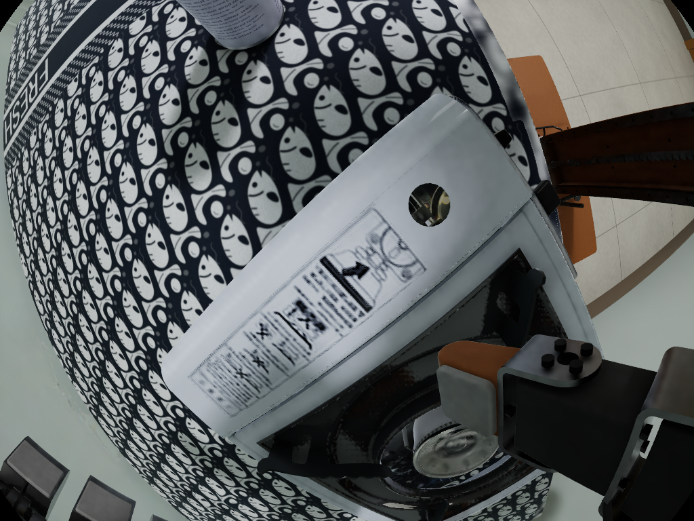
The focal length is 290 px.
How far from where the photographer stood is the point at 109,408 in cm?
28.8

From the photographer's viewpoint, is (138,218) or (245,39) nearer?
(245,39)

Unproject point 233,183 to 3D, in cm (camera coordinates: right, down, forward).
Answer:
(-9.1, -6.2, 21.2)

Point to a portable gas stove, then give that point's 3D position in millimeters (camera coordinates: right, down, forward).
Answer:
(320,305), at (-13, 23, 144)

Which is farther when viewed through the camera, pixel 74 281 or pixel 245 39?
pixel 74 281

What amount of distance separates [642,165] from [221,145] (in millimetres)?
608

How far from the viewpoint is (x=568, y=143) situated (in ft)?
1.505

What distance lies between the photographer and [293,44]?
0.185 meters

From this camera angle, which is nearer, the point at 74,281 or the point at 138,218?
the point at 138,218

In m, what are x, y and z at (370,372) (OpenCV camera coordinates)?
(0.013, 0.062, 0.150)

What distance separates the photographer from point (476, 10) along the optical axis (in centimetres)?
16.7

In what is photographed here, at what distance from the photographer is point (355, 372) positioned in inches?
6.02

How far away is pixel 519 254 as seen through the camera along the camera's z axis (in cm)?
13.3

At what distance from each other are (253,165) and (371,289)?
0.141 m

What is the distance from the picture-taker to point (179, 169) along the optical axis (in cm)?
21.1

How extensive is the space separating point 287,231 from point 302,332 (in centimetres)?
5.4

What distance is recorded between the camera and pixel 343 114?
7.77 inches

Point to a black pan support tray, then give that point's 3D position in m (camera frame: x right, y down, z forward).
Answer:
[496, 307], at (0.082, 0.026, 0.141)

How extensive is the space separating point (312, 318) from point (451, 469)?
17.2 cm
